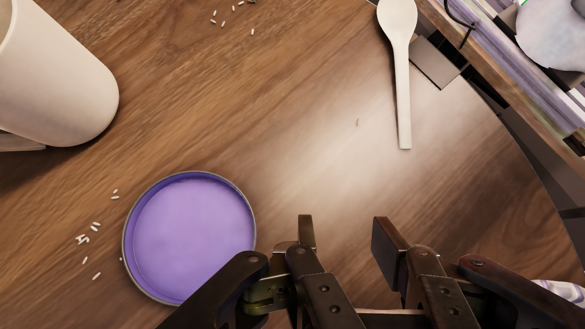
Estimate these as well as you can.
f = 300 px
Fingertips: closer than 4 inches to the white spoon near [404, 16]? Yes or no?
no

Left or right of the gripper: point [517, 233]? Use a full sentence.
In this image, point [517, 233] sits on the gripper's right.

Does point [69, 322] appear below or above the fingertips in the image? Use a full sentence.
In the image, point [69, 322] is below the fingertips.

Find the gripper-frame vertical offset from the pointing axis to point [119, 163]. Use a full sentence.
The TCP, moving up or down in the gripper's own frame to center on point [119, 163], needs to go 0.7 inches up.

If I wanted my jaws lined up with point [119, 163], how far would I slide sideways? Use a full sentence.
Relative to the jaws, the side-to-side position of point [119, 163] is 6.5 inches left.

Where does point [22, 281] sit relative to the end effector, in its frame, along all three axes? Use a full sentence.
Expressed in the hand's own frame, the displacement to point [22, 281] is 8.8 inches left, 2.4 inches down and 1.6 inches forward.

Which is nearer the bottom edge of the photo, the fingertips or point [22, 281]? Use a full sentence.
Point [22, 281] is closer to the bottom edge than the fingertips.

